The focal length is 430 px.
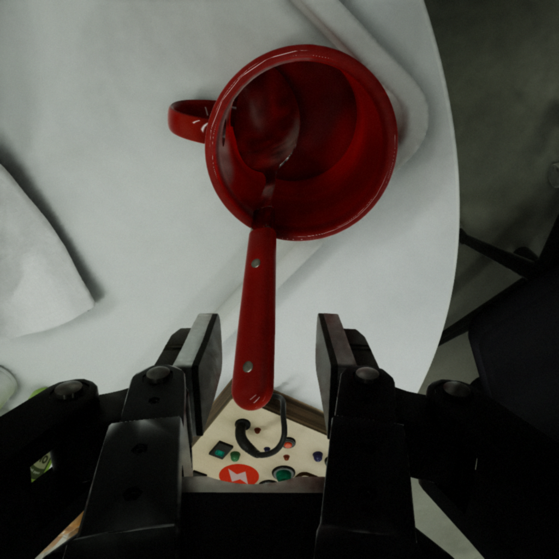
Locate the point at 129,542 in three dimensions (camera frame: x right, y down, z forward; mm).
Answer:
(-17, 30, 49)

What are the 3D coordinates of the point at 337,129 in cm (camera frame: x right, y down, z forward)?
(3.7, -9.5, 27.0)

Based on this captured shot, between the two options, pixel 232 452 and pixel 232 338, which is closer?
pixel 232 338

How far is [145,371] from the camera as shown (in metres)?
0.099

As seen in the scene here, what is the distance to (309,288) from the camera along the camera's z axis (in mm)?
342

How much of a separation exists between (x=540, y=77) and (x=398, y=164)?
0.913 metres

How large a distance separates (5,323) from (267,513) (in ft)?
1.055

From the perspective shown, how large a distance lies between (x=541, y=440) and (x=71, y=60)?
0.288 meters

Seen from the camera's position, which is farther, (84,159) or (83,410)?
(84,159)

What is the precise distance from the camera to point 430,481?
0.093m

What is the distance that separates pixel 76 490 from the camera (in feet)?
0.303

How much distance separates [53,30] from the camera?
0.241 m

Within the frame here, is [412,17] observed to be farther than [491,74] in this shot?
No

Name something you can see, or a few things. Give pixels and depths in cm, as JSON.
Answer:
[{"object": "red handled utensil", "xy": [273, 137], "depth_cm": 25.1}]

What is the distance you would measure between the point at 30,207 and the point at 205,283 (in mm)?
129

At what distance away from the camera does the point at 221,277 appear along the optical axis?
12.96 inches

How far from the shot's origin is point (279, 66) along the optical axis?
0.821 ft

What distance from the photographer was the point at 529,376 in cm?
76.7
